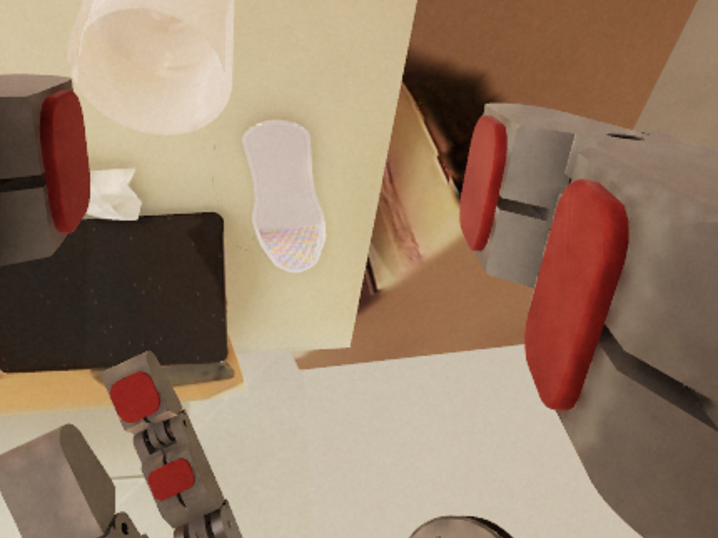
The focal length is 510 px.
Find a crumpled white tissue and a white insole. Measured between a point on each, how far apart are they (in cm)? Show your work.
Crumpled white tissue: at (109, 191), depth ≈ 48.9 cm
White insole: at (293, 236), depth ≈ 59.3 cm
Offset in the image plane ≈ 17.6 cm
Depth offset = 59.3 - 48.9 = 10.4 cm
Distance = √(offset in the image plane² + depth offset²) = √(17.6² + 10.4²) = 20.4 cm
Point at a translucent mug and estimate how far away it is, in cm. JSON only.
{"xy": [154, 52], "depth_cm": 31.3}
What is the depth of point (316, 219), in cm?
57.3
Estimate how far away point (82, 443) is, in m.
0.25
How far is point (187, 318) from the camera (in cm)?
58.2
